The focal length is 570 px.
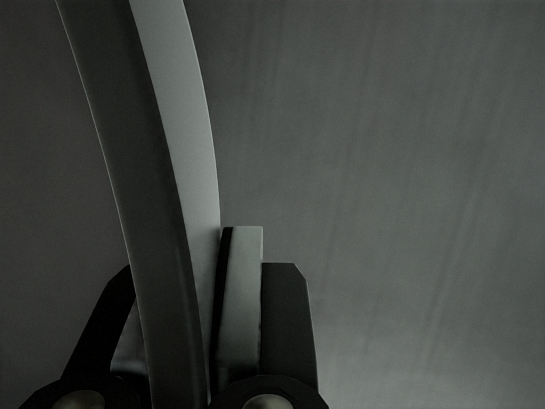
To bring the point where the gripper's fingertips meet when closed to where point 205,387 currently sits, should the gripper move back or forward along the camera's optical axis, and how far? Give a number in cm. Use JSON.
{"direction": "back", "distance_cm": 4.1}

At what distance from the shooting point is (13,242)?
0.146 m

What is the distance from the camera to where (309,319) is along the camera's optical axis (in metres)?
0.077

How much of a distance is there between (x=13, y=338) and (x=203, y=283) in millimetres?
123

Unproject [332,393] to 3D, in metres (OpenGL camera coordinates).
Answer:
(0.020, -0.062, -0.188)

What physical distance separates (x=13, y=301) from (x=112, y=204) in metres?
0.051

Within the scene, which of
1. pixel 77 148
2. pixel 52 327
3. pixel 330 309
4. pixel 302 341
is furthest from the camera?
pixel 330 309

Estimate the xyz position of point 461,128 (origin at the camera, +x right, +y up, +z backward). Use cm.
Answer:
(4.6, 1.8, -13.9)

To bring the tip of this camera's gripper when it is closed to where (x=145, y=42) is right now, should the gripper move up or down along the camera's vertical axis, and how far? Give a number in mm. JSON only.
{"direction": "up", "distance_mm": 26}

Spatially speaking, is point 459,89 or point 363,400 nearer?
point 459,89

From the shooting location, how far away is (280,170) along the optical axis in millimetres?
164

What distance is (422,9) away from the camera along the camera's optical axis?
5.23 inches

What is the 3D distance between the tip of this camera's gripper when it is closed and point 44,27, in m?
0.063

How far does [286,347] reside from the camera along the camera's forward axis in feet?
0.236

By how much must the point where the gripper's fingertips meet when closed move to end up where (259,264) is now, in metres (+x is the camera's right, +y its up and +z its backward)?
(0.008, 0.003, 0.018)

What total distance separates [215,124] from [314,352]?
0.107 meters

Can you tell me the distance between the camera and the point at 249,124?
16.3 cm

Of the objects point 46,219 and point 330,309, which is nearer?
point 46,219

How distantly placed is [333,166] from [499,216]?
0.146 ft

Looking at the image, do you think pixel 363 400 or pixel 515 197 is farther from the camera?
pixel 363 400

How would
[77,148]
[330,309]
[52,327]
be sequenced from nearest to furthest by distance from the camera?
[77,148] → [52,327] → [330,309]

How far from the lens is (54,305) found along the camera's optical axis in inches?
5.88

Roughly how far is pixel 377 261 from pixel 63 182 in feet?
0.284

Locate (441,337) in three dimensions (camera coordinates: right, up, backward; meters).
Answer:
(0.048, -0.038, -0.163)

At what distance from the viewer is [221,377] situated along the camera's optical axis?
0.209 feet

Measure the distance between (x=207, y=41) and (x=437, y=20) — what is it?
0.062m

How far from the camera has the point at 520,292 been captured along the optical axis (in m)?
0.148
